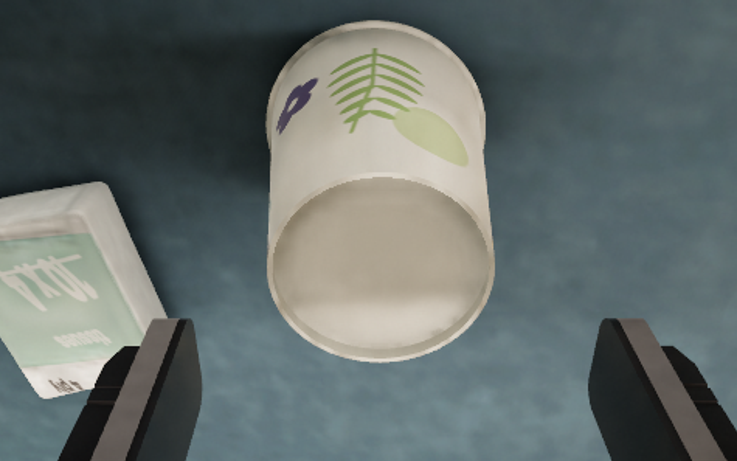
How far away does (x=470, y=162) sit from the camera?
0.563 feet

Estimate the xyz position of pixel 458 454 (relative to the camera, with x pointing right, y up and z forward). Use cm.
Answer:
(4.0, -9.9, 31.1)

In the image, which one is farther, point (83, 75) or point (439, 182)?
point (83, 75)

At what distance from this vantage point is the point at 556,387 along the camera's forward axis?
0.956 feet

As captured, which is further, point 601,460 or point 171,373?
point 601,460

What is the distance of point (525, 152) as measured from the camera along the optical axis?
0.781 ft

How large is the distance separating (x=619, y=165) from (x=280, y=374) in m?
0.155

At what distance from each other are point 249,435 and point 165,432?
198 millimetres

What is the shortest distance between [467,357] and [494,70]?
0.389 ft

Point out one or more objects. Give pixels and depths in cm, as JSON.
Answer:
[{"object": "white paper cup", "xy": [337, 208], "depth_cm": 15.6}]

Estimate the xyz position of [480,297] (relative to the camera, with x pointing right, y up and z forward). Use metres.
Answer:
(0.026, -0.016, 0.166)

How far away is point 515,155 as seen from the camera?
0.783 feet

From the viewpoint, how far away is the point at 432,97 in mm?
184

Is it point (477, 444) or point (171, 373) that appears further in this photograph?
point (477, 444)

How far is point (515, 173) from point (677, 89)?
57 millimetres

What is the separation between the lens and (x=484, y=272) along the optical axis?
164 millimetres

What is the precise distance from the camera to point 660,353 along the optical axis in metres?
0.122

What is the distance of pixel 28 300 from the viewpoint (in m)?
0.240
